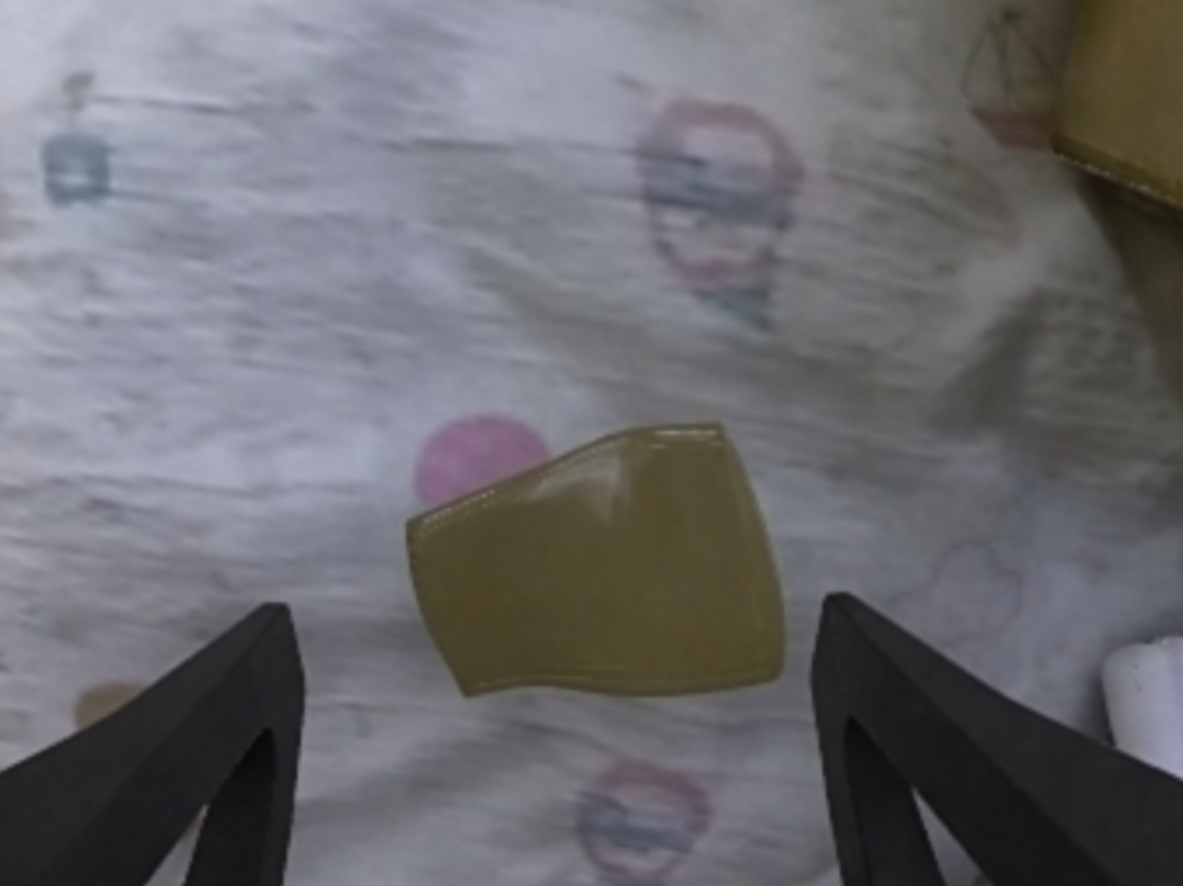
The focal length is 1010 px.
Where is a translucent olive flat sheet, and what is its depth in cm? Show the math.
Position in the image: (614, 607)
Opposite edges: (416, 603), (769, 544)
Apparent size = √((769 − 416)² + (603 − 544)²) = 358 px
Real size ≈ 4.6 cm
Distance = focal length × real size ÷ apparent size = 1010 × 4.6 ÷ 358 = 13.0 cm
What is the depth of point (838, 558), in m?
0.141
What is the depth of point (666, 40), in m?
0.134
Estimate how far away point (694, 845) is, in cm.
14.2
